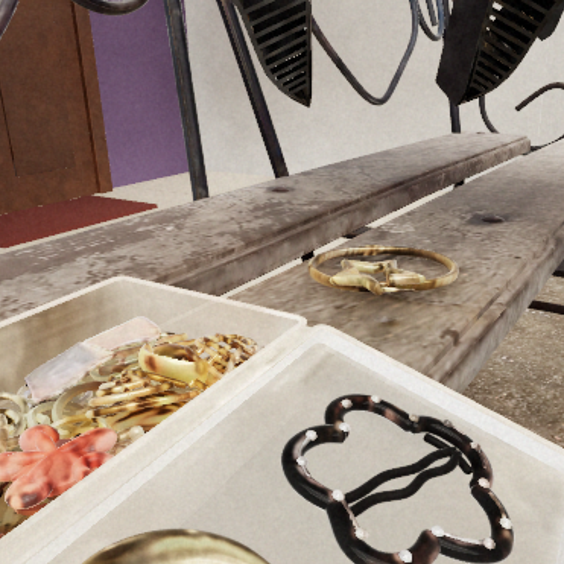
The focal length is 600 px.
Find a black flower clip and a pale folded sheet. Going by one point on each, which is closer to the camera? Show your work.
Black flower clip: at (500, 523), depth: about 11.3 cm
Pale folded sheet: at (73, 371), depth: about 14.5 cm
Depths: 11.3 < 14.5
Closer: black flower clip
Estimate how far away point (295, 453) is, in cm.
11.6
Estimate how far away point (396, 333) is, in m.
0.22
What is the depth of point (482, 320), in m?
0.24
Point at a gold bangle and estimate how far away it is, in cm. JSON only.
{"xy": [414, 251], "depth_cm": 29.9}
